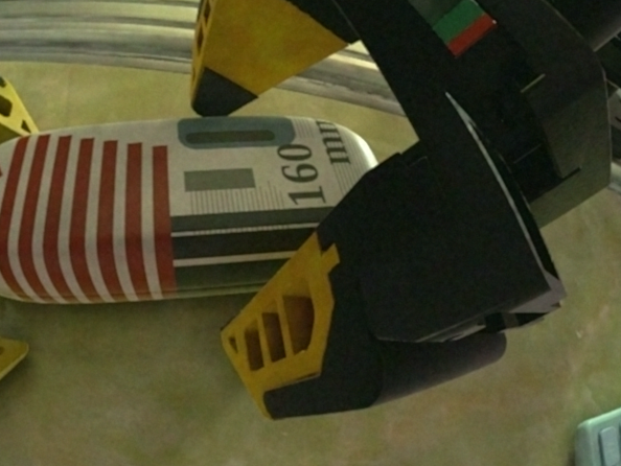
Let me know whether pixel (505,343) is farther from the camera than 5 inches.
Answer:
no
Let me know whether pixel (178,130) is farther from the camera than 3.3 inches.
Answer:
yes
Let me know whether pixel (329,458) is farther from the camera than 9 inches.
Answer:
no
Let me know whether pixel (180,107) is farther from the camera than 4 inches.
Answer:
yes
Let me know whether pixel (137,261) is farther from the camera than 7.3 inches.
Answer:
no
Let me know whether pixel (115,226) is farther from the camera than 8 inches.
Answer:
no
Estimate how far from the lens pixel (26,360) is.
Answer:
4.2 inches
Find the real distance, not the image one, between pixel (137,261) and pixel (180,107).
Answer:
4.2 inches
